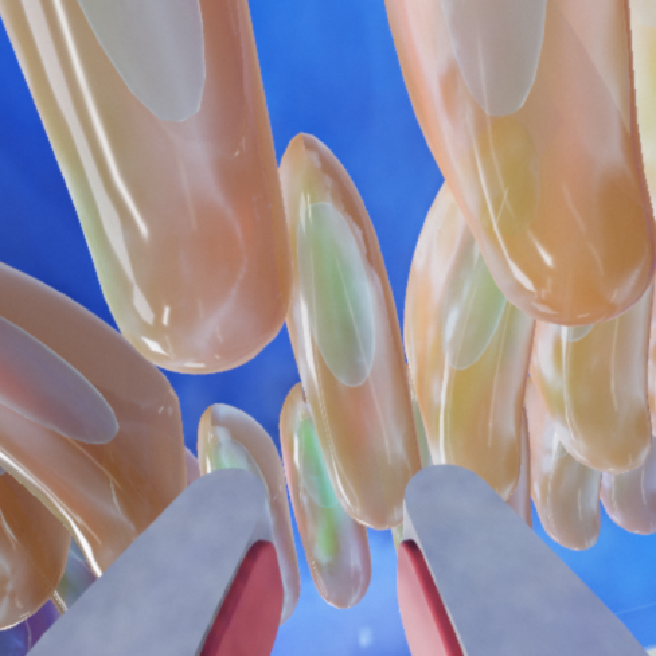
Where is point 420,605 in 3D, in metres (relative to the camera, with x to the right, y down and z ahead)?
(0.017, 0.051, 0.082)

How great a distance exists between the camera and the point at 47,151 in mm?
89

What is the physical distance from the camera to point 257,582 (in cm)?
8.8

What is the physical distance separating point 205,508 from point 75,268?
6.5cm

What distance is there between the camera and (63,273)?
110 millimetres

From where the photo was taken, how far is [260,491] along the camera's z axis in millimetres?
97

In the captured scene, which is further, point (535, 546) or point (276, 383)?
point (276, 383)

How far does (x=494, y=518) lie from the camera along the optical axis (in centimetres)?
8.7

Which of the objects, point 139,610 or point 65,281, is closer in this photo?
point 139,610

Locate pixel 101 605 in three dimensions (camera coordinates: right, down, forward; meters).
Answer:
(-0.039, 0.047, 0.080)

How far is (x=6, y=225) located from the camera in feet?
0.324

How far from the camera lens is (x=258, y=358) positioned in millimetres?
146

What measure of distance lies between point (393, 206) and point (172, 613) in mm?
95

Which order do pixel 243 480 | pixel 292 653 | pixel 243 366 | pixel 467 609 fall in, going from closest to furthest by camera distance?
pixel 467 609 < pixel 243 480 < pixel 243 366 < pixel 292 653

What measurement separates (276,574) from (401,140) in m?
0.099

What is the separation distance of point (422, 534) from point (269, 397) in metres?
0.088

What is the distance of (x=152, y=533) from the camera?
0.091 meters

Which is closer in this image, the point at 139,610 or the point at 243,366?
the point at 139,610

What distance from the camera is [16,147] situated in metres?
0.087

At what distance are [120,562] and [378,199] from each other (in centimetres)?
9.4

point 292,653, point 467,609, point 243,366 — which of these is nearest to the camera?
point 467,609

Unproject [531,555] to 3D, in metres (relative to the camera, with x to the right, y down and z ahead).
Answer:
(0.038, 0.041, 0.080)
